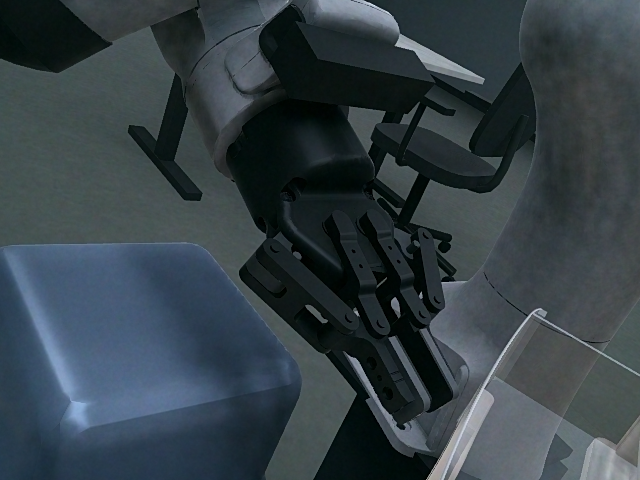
Quick one: depth of the spot at column 623, row 135?
[A] 36.7 cm [B] 21.5 cm
A
Estimate, in the real 3D scene, the distance from the spot at column 149, row 468 to the spot at column 32, row 359.
[A] 10.6 cm [B] 22.6 cm [C] 47.8 cm [D] 101.3 cm
A
Can you tell me which is farther away, the spot at column 126, row 11 or the spot at column 550, row 292?
[A] the spot at column 550, row 292 [B] the spot at column 126, row 11
A
What's the camera depth reading for the spot at column 32, row 359?
[A] 21.5 cm [B] 75.6 cm [C] 40.3 cm [D] 11.4 cm
C
Can you measure the spot at column 559, row 163 to the spot at column 126, row 11?
[A] 27.8 cm [B] 17.5 cm
A
Please verify whether the lens is less than 96 cm from the spot at column 149, row 468.
[A] Yes [B] No
A
How far away does the spot at column 250, row 147 sit from the point where this was shot?
[A] 123.8 cm [B] 33.4 cm [C] 64.3 cm [D] 238.4 cm
B
